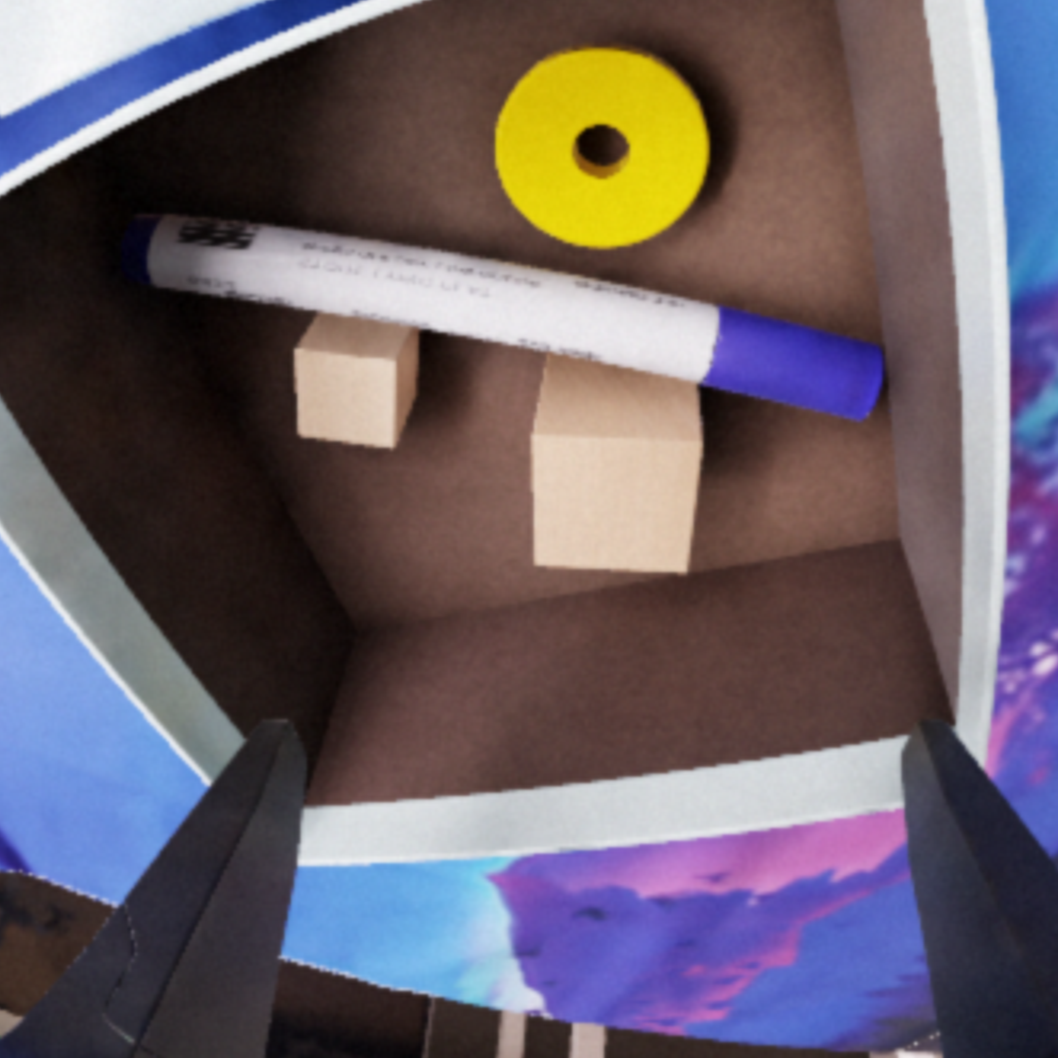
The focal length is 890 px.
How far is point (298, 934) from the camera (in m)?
0.373
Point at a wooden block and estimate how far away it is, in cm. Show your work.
Location: (624, 474)
Edge pixels: (534, 457), (699, 472)
Apparent span = √((699 − 534)² + (472 − 457)²) = 166 px
Real span ≈ 2.9 cm
Distance from the camera = focal length × real span / apparent span = 890 × 2.9 / 166 = 15.5 cm
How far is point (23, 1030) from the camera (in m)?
0.071
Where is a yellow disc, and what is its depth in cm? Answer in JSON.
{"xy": [557, 174], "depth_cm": 14.2}
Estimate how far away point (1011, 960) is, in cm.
8.6
